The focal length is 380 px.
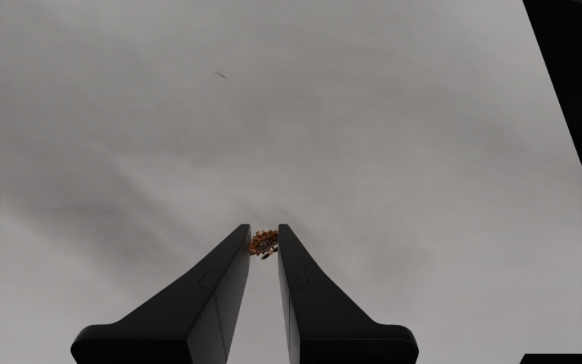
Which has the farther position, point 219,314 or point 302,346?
point 219,314

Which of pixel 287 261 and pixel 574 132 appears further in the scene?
pixel 574 132

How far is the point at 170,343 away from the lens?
89mm

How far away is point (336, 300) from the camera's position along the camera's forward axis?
4.05 inches

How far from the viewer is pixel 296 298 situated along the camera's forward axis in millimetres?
104

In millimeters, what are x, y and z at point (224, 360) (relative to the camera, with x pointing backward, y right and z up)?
(-126, -22, -59)

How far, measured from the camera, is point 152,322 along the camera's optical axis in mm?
94

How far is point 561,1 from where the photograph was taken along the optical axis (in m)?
0.552

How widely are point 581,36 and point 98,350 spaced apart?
0.607m

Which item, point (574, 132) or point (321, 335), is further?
point (574, 132)

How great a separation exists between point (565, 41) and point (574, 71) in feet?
0.236

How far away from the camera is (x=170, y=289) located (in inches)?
4.26

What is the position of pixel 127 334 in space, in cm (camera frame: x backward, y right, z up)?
(-8.9, -3.9, -3.6)

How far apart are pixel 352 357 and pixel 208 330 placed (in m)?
0.040

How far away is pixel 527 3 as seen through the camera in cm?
60.5

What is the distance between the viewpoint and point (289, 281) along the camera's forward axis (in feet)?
0.371

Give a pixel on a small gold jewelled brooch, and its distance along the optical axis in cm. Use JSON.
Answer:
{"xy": [257, 247], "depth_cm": 15.4}

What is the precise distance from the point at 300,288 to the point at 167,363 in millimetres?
40
